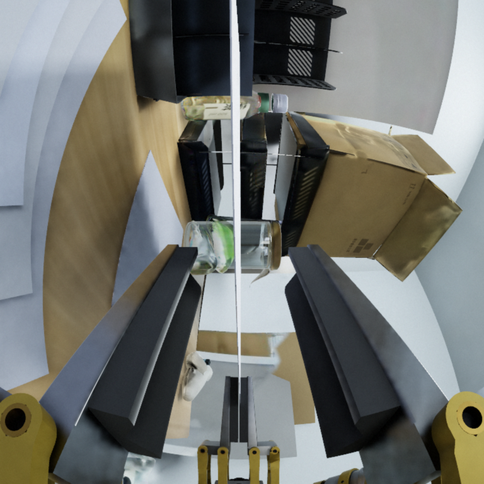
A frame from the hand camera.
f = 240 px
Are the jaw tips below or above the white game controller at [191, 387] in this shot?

above

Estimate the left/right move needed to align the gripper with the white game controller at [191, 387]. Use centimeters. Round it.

9cm to the left

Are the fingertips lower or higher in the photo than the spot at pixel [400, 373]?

higher

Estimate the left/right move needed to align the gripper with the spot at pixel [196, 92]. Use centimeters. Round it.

6cm to the left

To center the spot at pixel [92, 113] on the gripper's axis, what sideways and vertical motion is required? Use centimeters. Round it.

12cm to the left, 9cm up

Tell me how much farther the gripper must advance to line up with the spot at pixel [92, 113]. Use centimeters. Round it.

8cm

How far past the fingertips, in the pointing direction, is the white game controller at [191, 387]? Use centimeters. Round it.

18cm

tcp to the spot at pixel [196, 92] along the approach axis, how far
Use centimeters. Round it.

22cm

